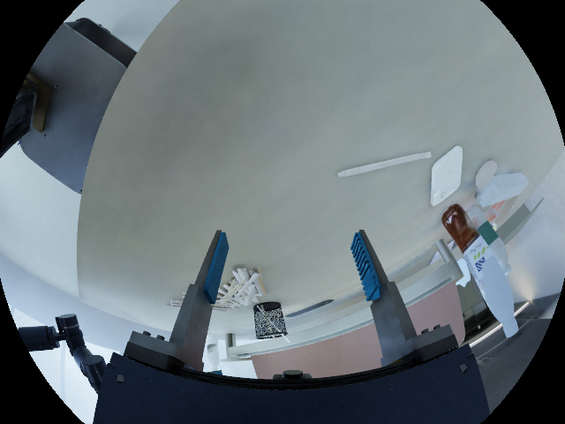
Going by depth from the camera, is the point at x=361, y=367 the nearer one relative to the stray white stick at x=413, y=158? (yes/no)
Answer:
no
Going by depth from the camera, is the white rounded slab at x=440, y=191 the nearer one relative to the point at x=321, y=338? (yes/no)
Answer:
yes
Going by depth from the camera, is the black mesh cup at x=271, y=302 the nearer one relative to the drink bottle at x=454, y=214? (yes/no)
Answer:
no
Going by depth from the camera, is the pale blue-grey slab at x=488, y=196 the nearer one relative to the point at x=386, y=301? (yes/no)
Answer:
no
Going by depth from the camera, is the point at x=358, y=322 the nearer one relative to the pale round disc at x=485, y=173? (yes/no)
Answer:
no
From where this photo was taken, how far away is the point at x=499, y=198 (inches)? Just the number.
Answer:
11.0
